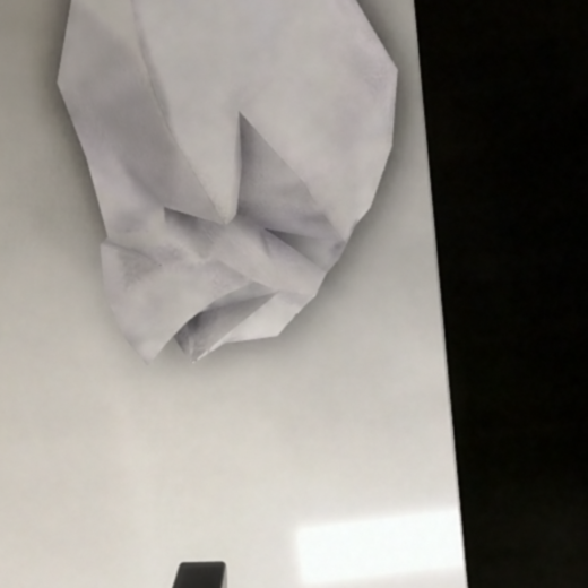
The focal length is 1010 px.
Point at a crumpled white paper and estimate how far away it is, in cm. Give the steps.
Location: (207, 236)
Edges: (79, 139), (396, 67)
Size in pixels = sqrt((396 - 79)**2 + (139 - 67)**2) = 325 px
Actual size ~ 6.7 cm
Distance = focal length * actual size / size in pixels = 1010 * 6.7 / 325 = 20.8 cm
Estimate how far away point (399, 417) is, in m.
0.246
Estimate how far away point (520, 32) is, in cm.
103.2
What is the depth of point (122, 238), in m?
0.204
